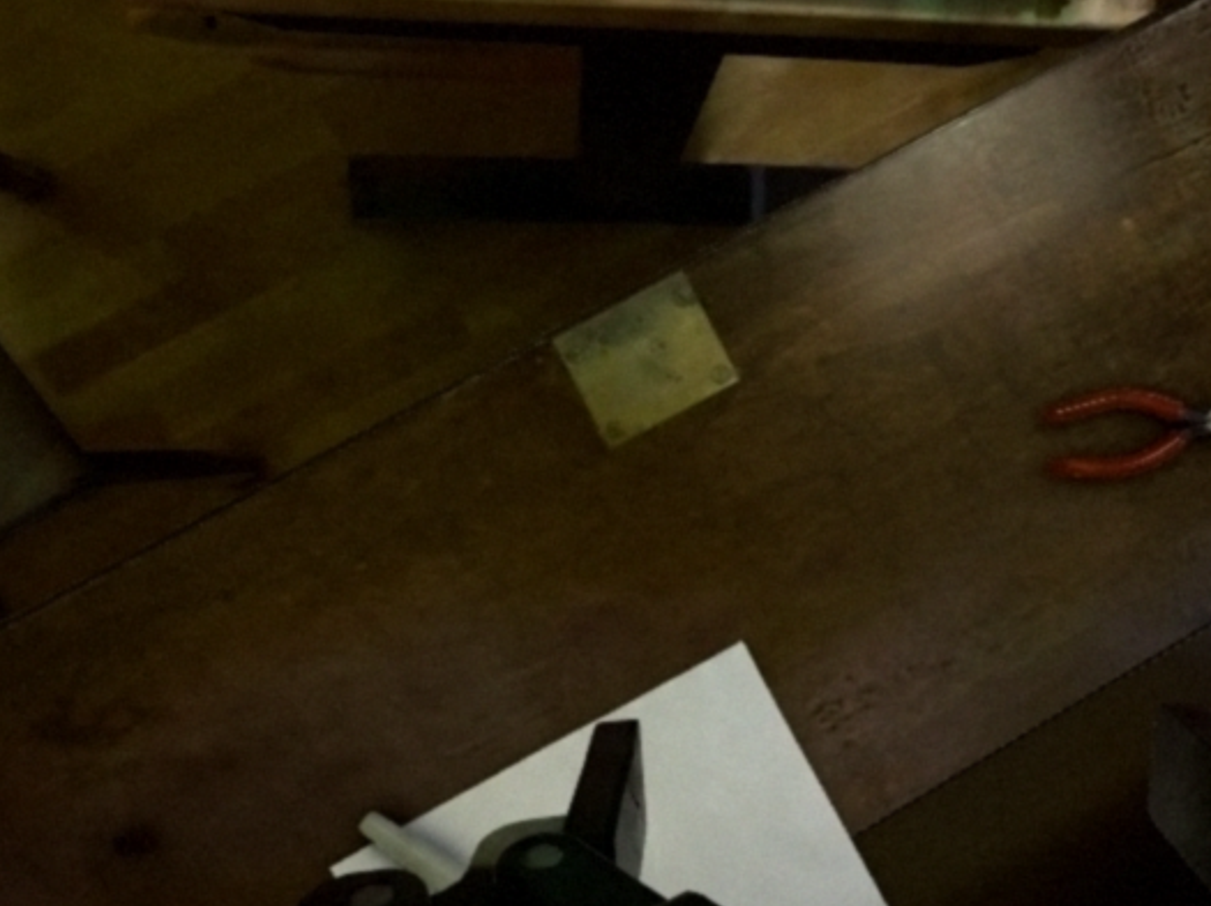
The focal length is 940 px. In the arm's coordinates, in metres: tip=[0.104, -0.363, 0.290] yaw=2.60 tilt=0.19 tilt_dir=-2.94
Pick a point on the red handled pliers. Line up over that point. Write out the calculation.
Red handled pliers: at (1166, 448)
Where the gripper would land: (682, 532)
Offset right in the picture ≈ 0.282 m
Offset up in the picture ≈ 0.037 m
Picture right, in the arm's axes = (cos(yaw), sin(yaw)) = (cos(2.60), sin(2.60)) = (-0.857, 0.516)
Picture up, in the arm's axes = (-sin(yaw), cos(yaw)) = (-0.516, -0.857)
Move = offset right × picture right + offset up × picture up = 0.282 × (-0.857, 0.516) + 0.037 × (-0.516, -0.857) = (-0.261, 0.114) m
New position = tip + move = (0.104, -0.363) + (-0.261, 0.114) = (-0.157, -0.249) m
Distance to move = √((-0.261)² + 0.114²) = 0.285 m
Already lined up (within 0.02 m)? 0.285 ≥ 0.02, so no
